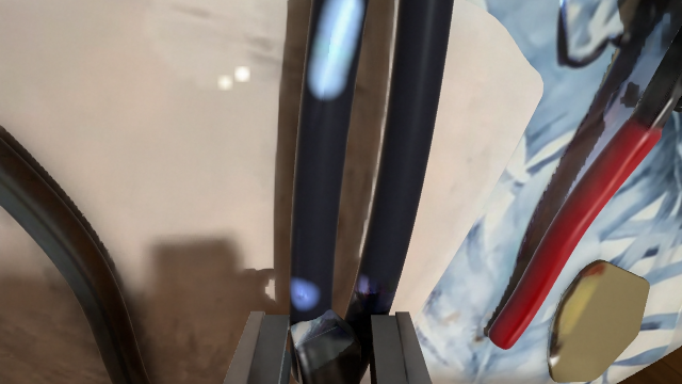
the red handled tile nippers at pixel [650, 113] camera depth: 16.0cm
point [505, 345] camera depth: 21.2cm
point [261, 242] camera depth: 16.4cm
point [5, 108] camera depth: 12.4cm
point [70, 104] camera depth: 12.8cm
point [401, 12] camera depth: 10.6cm
